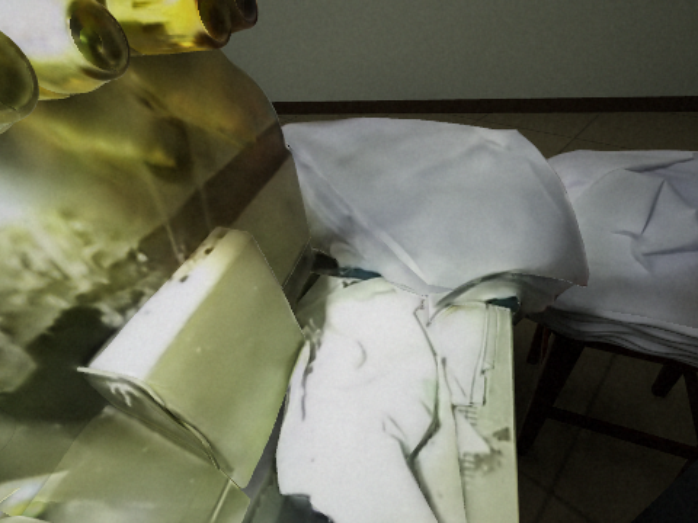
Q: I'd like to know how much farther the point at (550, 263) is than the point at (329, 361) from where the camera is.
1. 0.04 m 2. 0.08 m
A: 1
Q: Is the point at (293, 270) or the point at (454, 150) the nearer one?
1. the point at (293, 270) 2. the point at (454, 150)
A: 1
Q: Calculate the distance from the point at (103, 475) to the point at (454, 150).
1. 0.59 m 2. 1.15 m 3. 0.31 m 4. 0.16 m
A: 3
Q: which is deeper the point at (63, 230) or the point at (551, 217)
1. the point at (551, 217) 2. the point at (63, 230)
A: 1
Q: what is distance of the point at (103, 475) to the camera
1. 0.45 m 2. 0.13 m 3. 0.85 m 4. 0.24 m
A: 2
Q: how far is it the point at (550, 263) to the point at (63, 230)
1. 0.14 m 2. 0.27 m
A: 2
